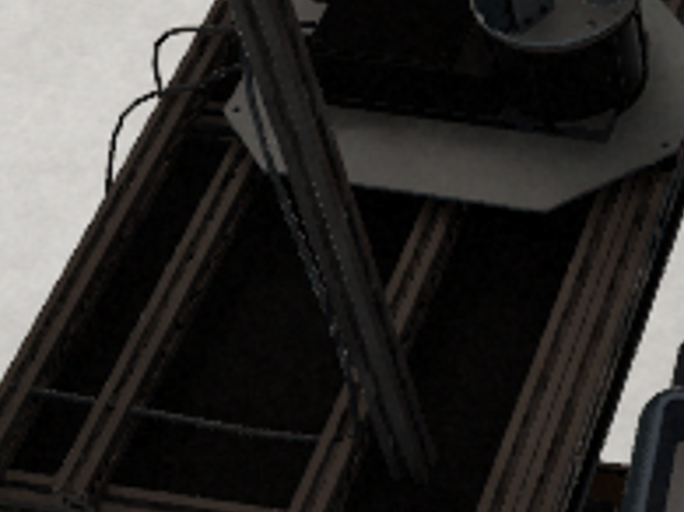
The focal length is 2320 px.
<question>How much distance separates the camera from pixel x=503, y=243?</question>
<answer>Close to 1.38 meters.</answer>
<question>is pixel x=643, y=422 behind pixel x=398, y=275 depth-wise
Return a boolean.</question>
<answer>False</answer>
<question>Estimate depth: pixel x=643, y=496.</question>
<answer>Maybe 1.09 meters.</answer>
<question>Is pixel x=338, y=205 less than 2 meters away from where the picture was taken? Return a boolean.</question>
<answer>True</answer>
<question>How far away from the viewer does pixel x=296, y=306 sit?</question>
<answer>Depth: 1.38 meters.</answer>
